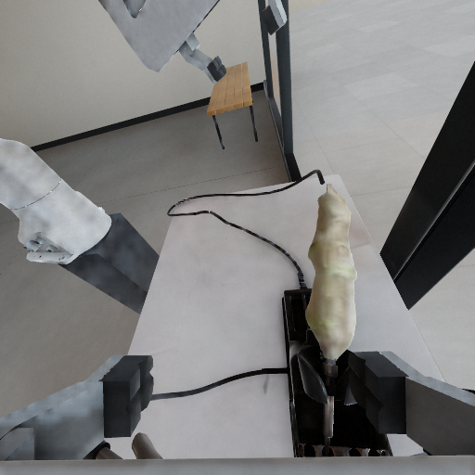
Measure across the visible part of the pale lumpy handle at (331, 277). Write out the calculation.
Physical size ≈ 18.8 cm
Edges: (329, 384), (333, 188)
Size in the image = √((333 − 329)² + (384 − 188)²) = 196 px
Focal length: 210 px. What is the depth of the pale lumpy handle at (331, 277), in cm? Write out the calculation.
Depth = focal length × physical size / size in the image = 210 × 18.8 / 196 = 20.1 cm
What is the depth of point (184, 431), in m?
0.243
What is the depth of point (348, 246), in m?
0.200
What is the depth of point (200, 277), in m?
0.376
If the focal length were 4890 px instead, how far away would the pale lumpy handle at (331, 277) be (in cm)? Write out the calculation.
Depth = focal length × physical size / size in the image = 4890 × 18.8 / 196 = 469.0 cm
